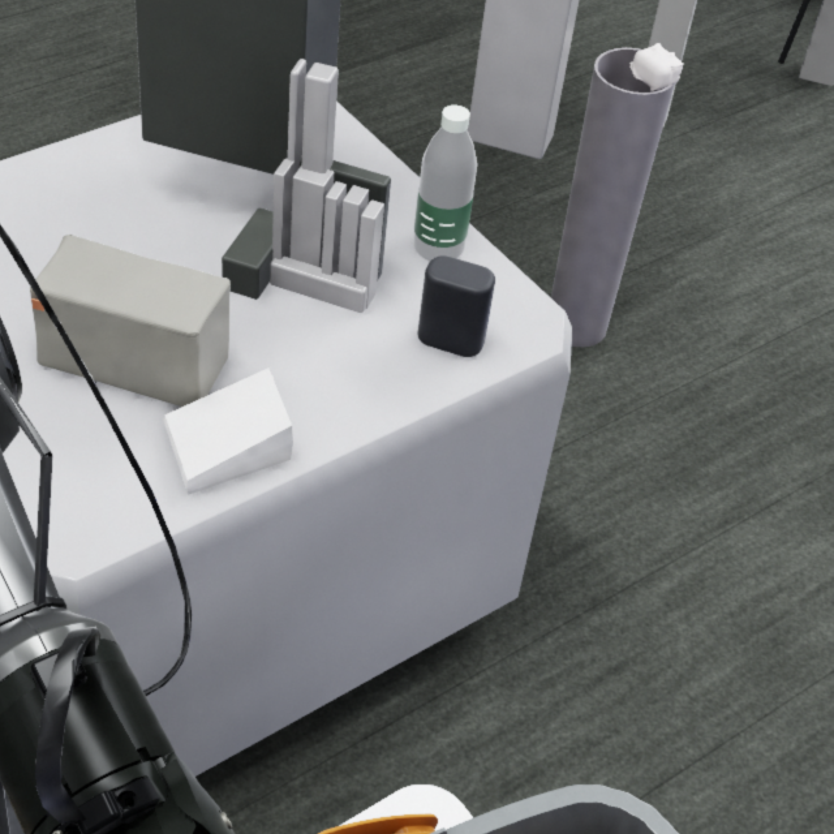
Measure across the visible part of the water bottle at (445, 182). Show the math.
Physical size ~ 6.1 cm
Edges: (419, 179), (474, 186)
Apparent size = sqrt((474 - 419)**2 + (186 - 179)**2) = 55 px
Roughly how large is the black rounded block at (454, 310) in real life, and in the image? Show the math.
Physical size ~ 10.5 cm
Edges: (447, 351), (463, 260)
Apparent size = sqrt((463 - 447)**2 + (351 - 260)**2) = 92 px
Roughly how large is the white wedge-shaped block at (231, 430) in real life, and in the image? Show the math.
Physical size ~ 11.9 cm
Edges: (173, 452), (286, 411)
Apparent size = sqrt((286 - 173)**2 + (452 - 411)**2) = 120 px
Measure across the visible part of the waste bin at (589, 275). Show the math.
Physical size ~ 10.8 cm
Edges: (572, 182), (642, 202)
Apparent size = sqrt((642 - 572)**2 + (202 - 182)**2) = 73 px
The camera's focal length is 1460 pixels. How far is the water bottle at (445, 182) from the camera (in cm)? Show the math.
Depth = focal length * physical size / apparent size = 1460 * 6.1 / 55 = 161.9 cm
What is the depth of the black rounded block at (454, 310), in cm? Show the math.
Depth = focal length * physical size / apparent size = 1460 * 10.5 / 92 = 166.6 cm
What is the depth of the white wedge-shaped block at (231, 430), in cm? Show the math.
Depth = focal length * physical size / apparent size = 1460 * 11.9 / 120 = 144.8 cm
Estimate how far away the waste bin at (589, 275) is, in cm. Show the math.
Depth = focal length * physical size / apparent size = 1460 * 10.8 / 73 = 216.0 cm
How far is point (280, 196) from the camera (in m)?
1.577
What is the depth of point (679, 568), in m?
2.067
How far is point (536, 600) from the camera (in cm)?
201.7
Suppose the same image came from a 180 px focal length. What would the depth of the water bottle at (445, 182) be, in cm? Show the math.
Depth = focal length * physical size / apparent size = 180 * 6.1 / 55 = 20.0 cm
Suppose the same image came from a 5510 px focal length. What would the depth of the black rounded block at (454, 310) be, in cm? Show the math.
Depth = focal length * physical size / apparent size = 5510 * 10.5 / 92 = 628.9 cm
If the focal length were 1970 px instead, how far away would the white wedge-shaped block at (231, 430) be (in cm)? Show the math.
Depth = focal length * physical size / apparent size = 1970 * 11.9 / 120 = 195.4 cm
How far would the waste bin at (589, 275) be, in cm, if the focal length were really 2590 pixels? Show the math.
Depth = focal length * physical size / apparent size = 2590 * 10.8 / 73 = 383.2 cm
